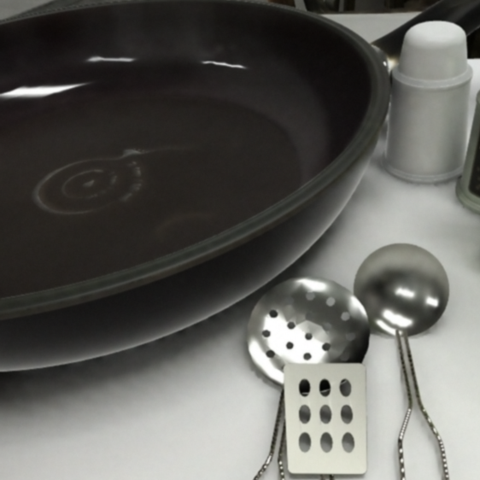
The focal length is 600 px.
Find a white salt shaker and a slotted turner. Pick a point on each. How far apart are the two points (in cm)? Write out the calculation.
White salt shaker: pixel (424, 127), depth ≈ 29.4 cm
Slotted turner: pixel (296, 463), depth ≈ 19.1 cm
Gap across the image ≈ 14.6 cm
Depth gap = 29.4 − 19.1 = 10.3 cm
Distance = √(gap across the image² + depth gap²) = √(14.6² + 10.3²) = 17.9 cm
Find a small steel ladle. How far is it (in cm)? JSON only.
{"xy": [392, 298], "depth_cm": 23.9}
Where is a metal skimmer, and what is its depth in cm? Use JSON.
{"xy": [283, 357], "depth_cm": 22.5}
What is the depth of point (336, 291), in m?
0.232
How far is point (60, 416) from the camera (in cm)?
21.8
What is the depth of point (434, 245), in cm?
27.3
